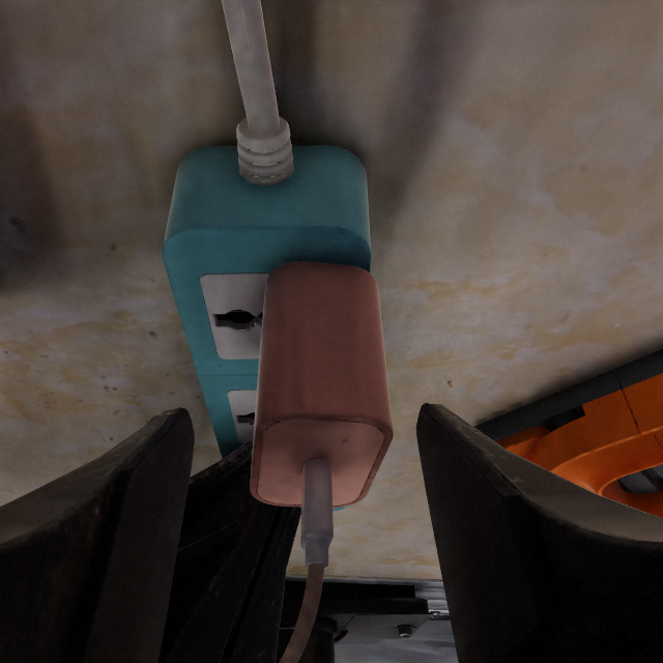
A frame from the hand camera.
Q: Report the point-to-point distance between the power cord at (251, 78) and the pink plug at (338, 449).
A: around 0.078 m
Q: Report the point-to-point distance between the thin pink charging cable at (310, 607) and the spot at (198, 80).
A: around 0.116 m
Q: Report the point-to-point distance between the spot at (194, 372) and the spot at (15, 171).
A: around 0.097 m
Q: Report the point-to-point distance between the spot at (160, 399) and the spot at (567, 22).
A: around 0.190 m
